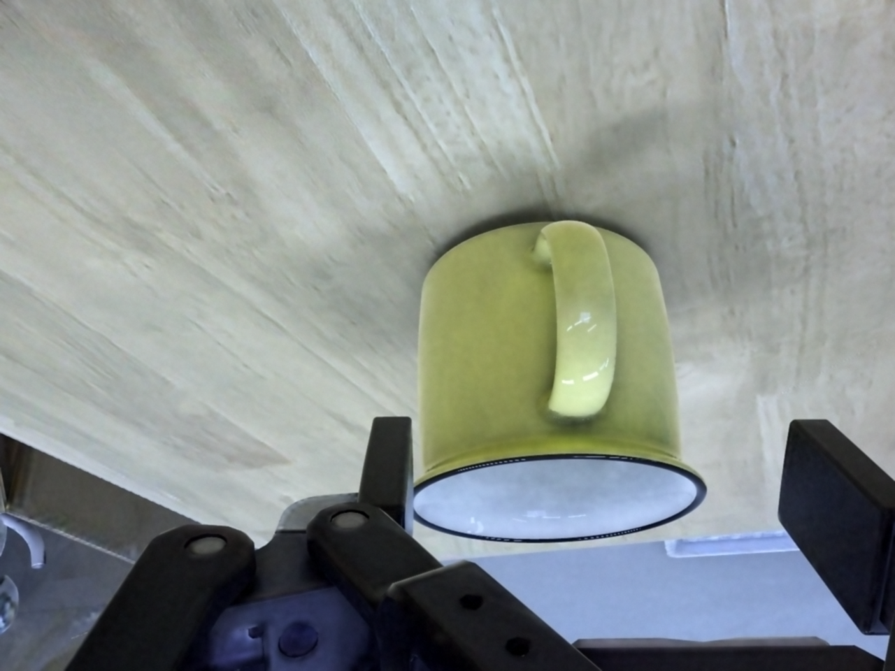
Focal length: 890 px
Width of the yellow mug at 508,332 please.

8.3 cm

